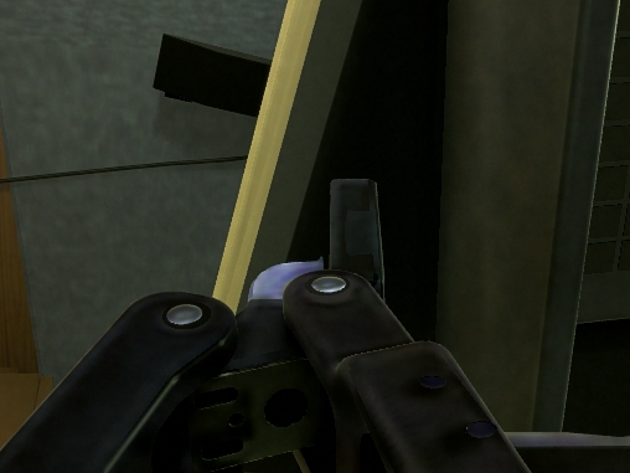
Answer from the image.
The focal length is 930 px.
How much lateral travel brings the tool tip in line with the spot at <406, 9> (metres)?
Answer: left: 0.010 m
Report the depth value at the spot at <433, 88>.
A) 0.386 m
B) 0.206 m
C) 1.353 m
D) 0.722 m
Answer: A
How much do the fingers need to go left or right to get in line with the spot at <390, 30> (metres)?
Answer: left: 0.016 m
